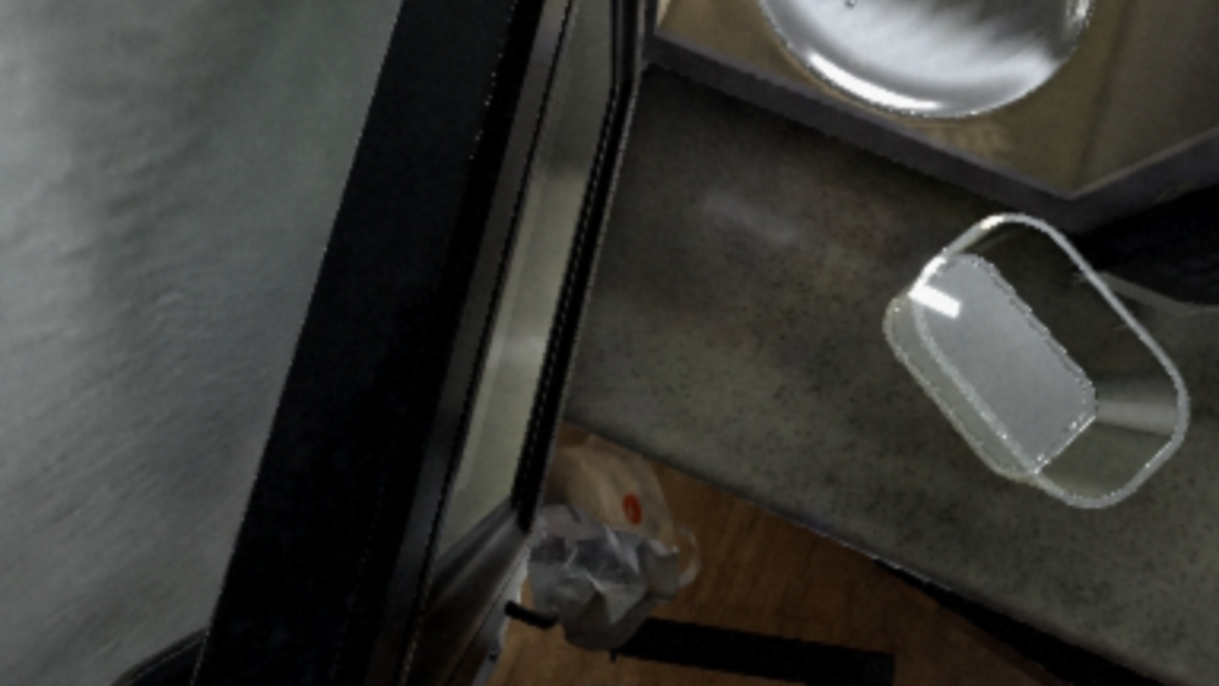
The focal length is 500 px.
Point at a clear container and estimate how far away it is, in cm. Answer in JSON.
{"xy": [1042, 325], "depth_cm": 39.3}
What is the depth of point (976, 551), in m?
0.374
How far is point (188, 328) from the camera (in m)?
0.172
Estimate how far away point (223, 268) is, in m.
0.175
